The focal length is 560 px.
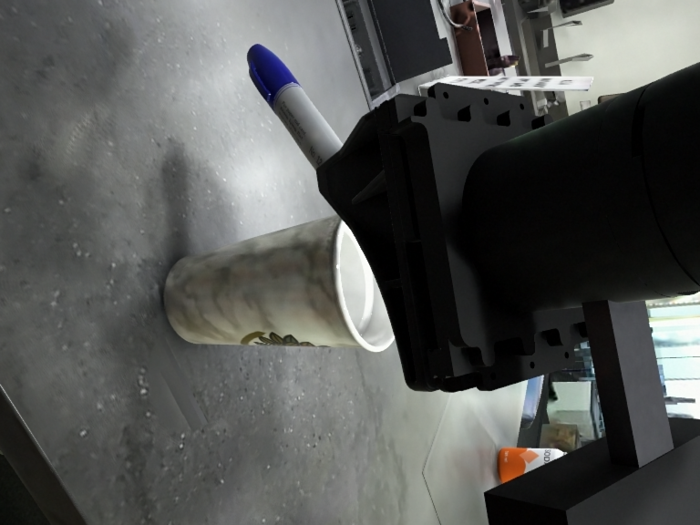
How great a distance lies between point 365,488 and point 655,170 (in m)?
0.55

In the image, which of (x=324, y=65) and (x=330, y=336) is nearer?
(x=330, y=336)

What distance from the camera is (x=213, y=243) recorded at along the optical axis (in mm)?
443

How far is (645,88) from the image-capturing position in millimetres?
140

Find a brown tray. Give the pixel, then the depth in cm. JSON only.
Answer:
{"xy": [477, 54], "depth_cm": 117.4}

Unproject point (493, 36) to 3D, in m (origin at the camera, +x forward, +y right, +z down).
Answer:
(1.316, 0.334, -0.525)

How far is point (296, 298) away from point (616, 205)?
218mm

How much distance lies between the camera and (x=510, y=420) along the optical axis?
3.908ft

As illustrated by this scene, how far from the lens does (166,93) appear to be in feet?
1.37

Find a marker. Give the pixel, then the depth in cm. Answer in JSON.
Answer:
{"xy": [291, 97], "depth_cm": 29.4}

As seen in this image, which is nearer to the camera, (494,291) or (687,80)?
(687,80)

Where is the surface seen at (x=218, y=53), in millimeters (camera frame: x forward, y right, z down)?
(478, -111, -177)

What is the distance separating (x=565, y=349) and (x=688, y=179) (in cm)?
9.5

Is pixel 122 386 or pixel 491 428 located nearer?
pixel 122 386

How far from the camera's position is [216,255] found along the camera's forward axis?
0.38 metres

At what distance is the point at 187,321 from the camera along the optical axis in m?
0.38

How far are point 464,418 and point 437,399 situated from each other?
12.8cm

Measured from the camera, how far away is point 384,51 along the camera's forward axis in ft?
2.68

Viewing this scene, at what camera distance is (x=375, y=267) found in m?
0.21
